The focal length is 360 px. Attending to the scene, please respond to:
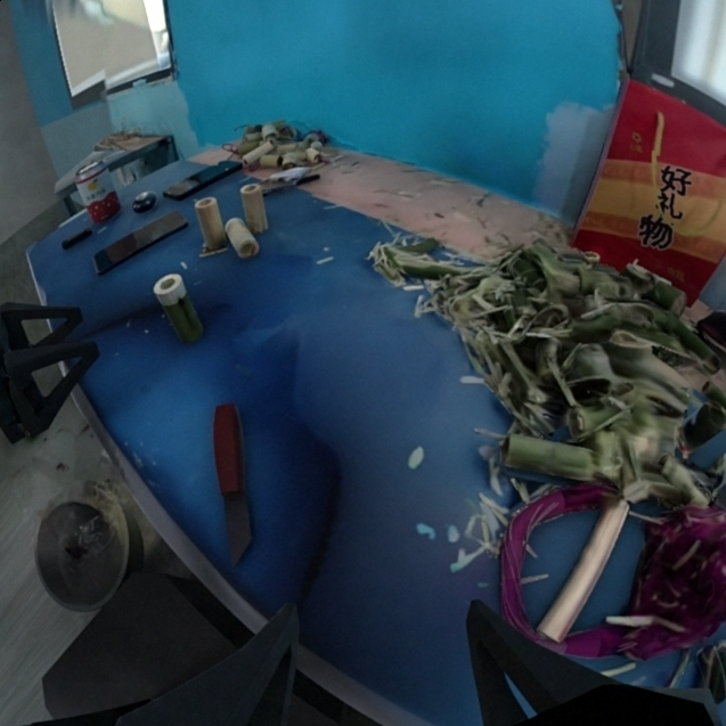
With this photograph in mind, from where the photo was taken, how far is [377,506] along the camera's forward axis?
224 millimetres

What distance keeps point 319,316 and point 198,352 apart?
0.119 metres

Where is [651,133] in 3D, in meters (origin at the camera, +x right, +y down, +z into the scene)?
(0.330, -0.265, 0.254)

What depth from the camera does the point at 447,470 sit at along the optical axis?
23.9 cm

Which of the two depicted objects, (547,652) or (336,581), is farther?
(336,581)

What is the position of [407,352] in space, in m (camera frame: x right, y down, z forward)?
(0.038, -0.009, 0.305)

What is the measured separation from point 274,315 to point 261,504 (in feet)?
0.595

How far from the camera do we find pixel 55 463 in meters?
0.978

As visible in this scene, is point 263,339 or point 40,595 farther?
point 40,595

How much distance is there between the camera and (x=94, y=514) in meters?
0.872

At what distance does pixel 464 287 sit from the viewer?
0.341m

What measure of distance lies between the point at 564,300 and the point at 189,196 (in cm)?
59.5

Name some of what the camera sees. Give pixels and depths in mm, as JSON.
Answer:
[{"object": "curved purple band", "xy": [617, 639], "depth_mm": 136}, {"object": "red paper gift bag", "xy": [665, 185], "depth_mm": 277}]

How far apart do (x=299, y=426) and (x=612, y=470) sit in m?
0.236

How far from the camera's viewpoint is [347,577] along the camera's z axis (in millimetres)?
195

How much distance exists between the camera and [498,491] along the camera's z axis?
227 mm

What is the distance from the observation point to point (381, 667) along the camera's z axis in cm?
15.7

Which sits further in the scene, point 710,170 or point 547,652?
point 710,170
